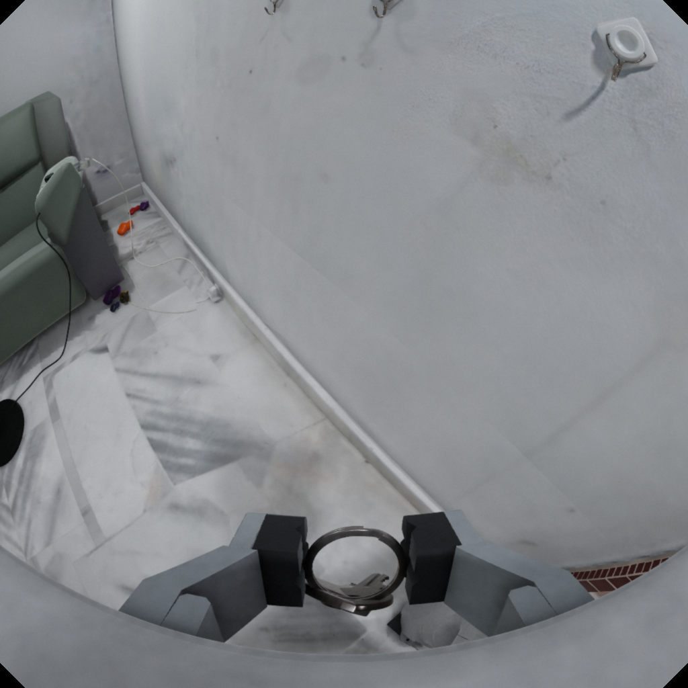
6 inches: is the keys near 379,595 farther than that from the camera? no
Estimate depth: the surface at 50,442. 30.5 inches
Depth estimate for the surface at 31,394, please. 33.8 inches
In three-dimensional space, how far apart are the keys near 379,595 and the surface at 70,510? 45.7 inches
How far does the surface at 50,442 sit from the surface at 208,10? 53.4 inches
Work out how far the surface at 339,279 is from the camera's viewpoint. 22.4 inches
